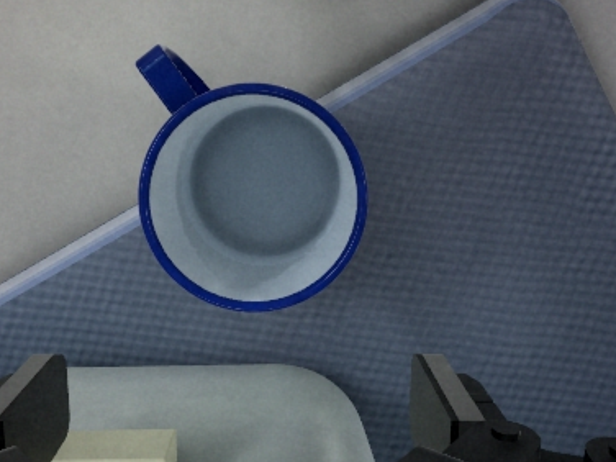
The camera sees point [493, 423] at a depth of one hundred twenty-one millimetres.
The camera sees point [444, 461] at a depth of one hundred one millimetres.
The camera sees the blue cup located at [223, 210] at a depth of two hundred ninety-three millimetres.
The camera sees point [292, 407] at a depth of two hundred fifty-seven millimetres.
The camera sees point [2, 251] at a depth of three hundred seventeen millimetres.
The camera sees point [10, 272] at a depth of three hundred nineteen millimetres.
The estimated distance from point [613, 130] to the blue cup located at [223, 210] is one hundred seventy-seven millimetres.
